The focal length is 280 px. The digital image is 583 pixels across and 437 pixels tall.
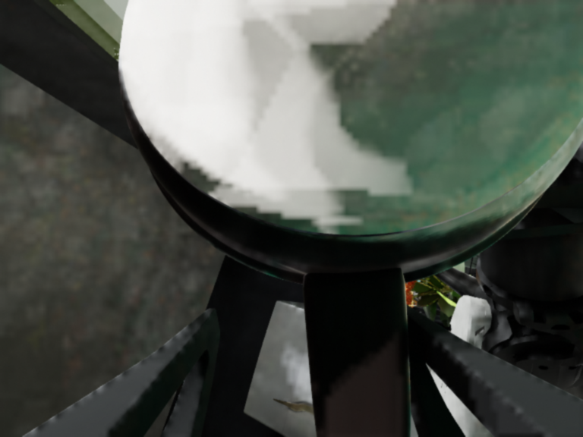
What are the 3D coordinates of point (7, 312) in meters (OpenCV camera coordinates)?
(-1.285, 0.425, 1.265)

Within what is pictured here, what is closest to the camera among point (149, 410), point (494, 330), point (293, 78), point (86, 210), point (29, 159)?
point (149, 410)

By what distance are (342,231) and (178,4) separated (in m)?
0.104

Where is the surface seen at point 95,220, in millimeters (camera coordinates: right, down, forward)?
(-1073, 10, 1527)

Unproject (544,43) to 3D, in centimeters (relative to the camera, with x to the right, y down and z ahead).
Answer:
(7.7, -5.3, 8.5)

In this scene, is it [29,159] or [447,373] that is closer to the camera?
[447,373]

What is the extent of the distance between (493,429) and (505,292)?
6.17 inches

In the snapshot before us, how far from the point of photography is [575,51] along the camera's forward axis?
8.4 centimetres

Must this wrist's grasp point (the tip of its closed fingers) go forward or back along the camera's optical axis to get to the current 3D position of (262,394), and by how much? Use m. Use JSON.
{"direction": "forward", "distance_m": 1.310}

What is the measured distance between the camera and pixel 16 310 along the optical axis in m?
1.292

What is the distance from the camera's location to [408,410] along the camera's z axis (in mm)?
77

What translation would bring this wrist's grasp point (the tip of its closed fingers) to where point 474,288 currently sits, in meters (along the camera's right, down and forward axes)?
(0.265, 0.064, 0.300)

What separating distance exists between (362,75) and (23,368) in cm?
199.6

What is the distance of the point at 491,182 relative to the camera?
7.6cm

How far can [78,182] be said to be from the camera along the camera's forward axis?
1.419 m

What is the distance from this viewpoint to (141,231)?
1.794 m

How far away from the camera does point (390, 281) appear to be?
3.36 inches

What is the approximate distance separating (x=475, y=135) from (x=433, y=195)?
22 mm

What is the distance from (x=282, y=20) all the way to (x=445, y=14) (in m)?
0.054

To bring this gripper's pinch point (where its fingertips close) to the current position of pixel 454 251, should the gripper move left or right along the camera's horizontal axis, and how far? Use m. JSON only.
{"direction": "right", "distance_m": 0.046}

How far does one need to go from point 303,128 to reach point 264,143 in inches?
0.50

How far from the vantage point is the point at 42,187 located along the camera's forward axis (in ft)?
4.228

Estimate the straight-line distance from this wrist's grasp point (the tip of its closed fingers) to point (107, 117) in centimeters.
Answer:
156.8

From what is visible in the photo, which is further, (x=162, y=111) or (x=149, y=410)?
(x=162, y=111)

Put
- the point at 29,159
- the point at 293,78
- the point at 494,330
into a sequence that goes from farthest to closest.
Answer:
the point at 29,159
the point at 494,330
the point at 293,78

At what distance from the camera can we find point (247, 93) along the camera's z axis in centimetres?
9.0

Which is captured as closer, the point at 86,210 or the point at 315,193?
the point at 315,193
